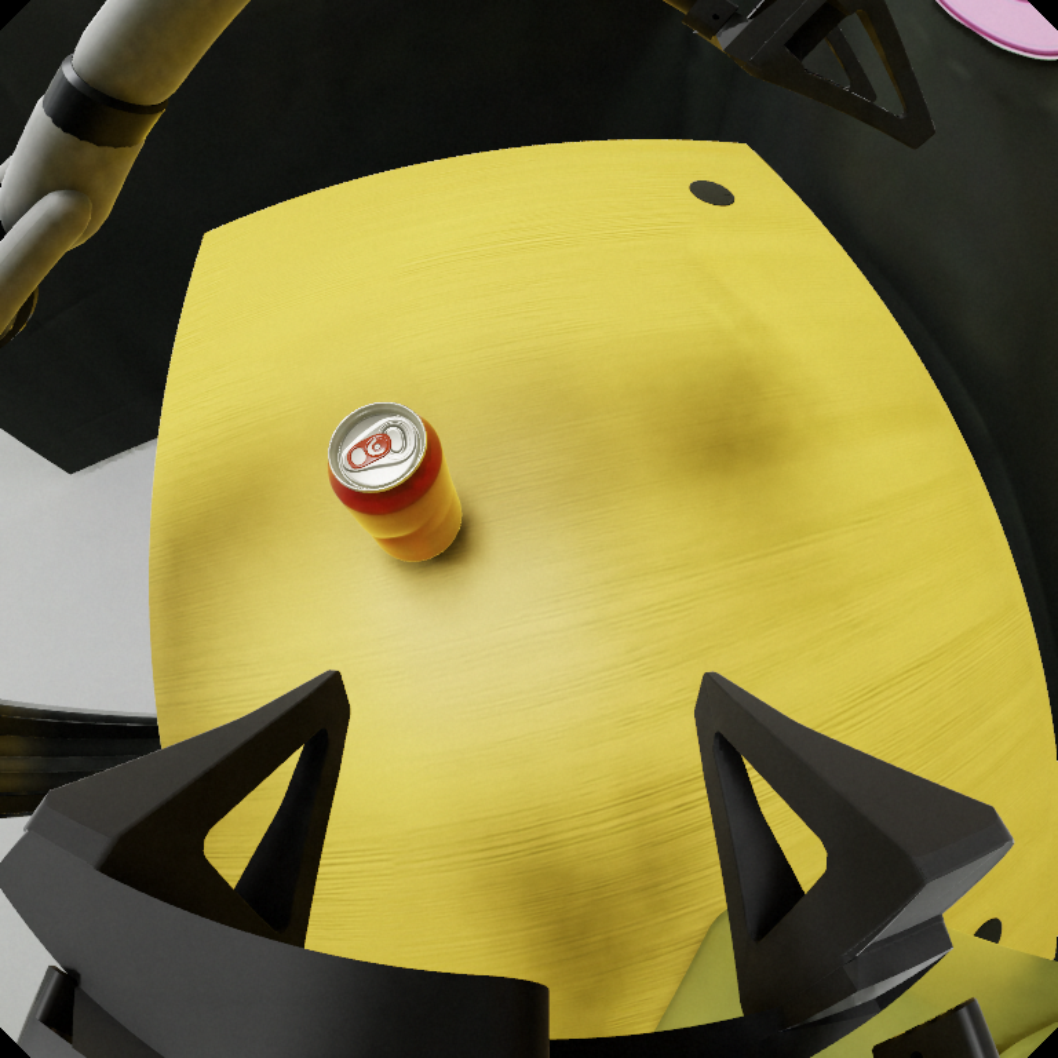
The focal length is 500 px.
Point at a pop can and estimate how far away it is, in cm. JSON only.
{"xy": [391, 495], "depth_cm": 24.6}
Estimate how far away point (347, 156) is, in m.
0.692
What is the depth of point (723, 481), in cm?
36.4
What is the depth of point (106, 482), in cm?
121.6
